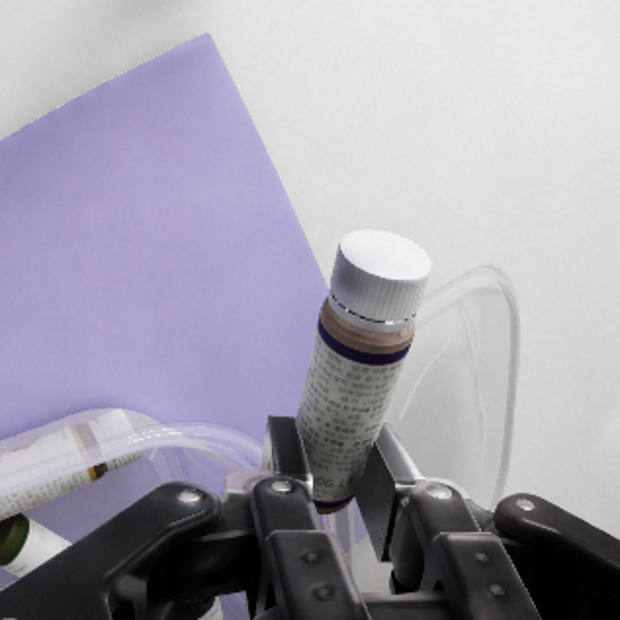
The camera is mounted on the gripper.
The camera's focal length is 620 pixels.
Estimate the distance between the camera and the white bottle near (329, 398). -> 142 mm
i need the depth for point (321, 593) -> 84 mm
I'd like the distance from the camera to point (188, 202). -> 224 mm
